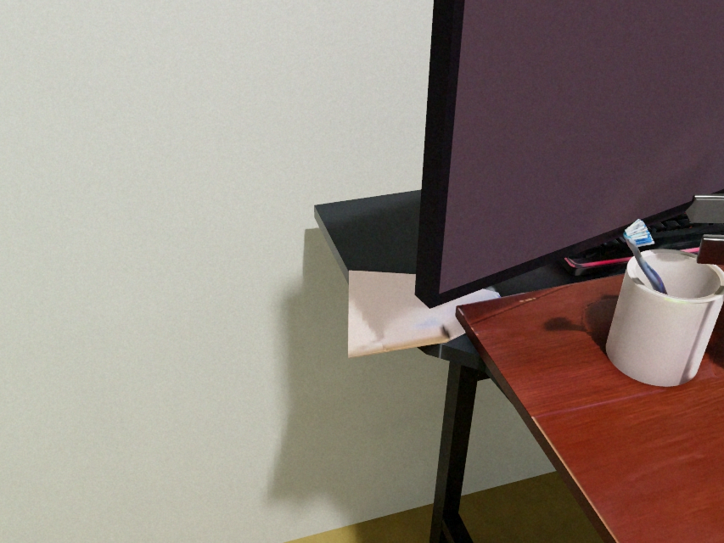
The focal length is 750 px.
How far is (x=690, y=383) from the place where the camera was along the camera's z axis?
0.665 meters

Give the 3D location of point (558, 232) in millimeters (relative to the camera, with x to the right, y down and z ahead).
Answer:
(170, -33, 648)

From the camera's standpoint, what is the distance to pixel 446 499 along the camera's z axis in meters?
1.242

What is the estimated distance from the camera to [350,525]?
4.604 feet

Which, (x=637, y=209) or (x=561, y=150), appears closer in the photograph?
(x=561, y=150)

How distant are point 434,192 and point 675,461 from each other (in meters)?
0.287

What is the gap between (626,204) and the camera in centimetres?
68.0

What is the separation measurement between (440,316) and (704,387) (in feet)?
0.814

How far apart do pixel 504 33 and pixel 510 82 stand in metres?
0.038

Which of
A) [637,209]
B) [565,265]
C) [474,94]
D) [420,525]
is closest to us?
[474,94]

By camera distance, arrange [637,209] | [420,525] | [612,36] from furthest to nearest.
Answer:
[420,525] > [637,209] > [612,36]

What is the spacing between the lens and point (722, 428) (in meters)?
0.622

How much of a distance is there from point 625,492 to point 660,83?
1.079 feet

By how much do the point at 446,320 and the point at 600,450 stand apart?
0.678 feet

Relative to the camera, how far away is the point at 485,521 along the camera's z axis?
4.643ft

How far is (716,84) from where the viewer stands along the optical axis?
658mm

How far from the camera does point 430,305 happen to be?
0.608 meters

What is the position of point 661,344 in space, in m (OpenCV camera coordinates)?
(0.254, 0.061, 0.635)

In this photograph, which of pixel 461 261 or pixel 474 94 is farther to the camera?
pixel 461 261

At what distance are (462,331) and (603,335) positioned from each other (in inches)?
5.25

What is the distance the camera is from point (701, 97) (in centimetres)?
65.7

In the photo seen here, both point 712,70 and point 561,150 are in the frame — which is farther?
point 712,70

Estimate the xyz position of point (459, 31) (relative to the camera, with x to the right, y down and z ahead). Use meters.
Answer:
(0.063, -0.154, 0.483)
